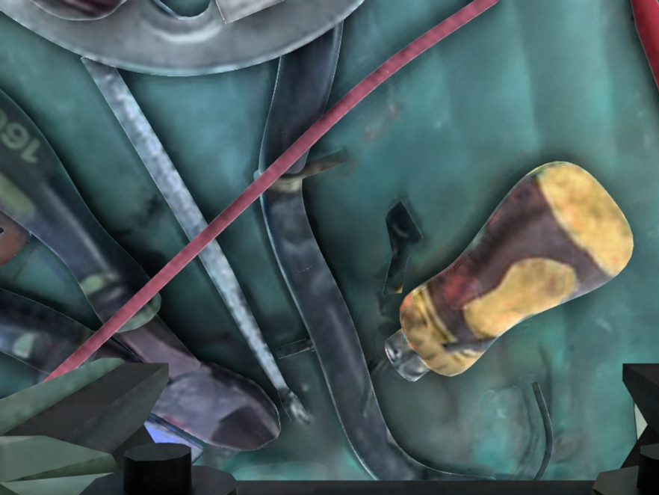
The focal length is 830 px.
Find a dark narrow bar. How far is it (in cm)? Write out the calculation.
Position in the image: (296, 348)
Endpoints: (276, 356), (312, 342)
Apparent span = √((312 − 276)² + (356 − 342)²) = 39 px
True span ≈ 1.2 cm
Depth = focal length × true span / apparent span = 830 × 1.2 / 39 = 25.5 cm
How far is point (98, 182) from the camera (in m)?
0.214
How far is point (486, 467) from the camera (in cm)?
27.4
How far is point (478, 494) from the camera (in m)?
0.073
